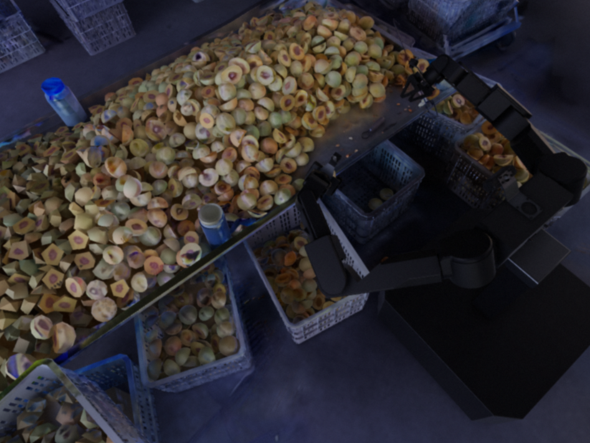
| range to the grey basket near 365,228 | 5.6 feet. |
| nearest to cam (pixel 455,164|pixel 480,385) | Pixel 480,385. |
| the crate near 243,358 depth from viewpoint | 4.7 feet. |
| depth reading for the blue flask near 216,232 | 4.3 feet. |
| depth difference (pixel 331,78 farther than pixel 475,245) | 2.0 feet. |
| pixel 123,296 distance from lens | 4.2 feet. |
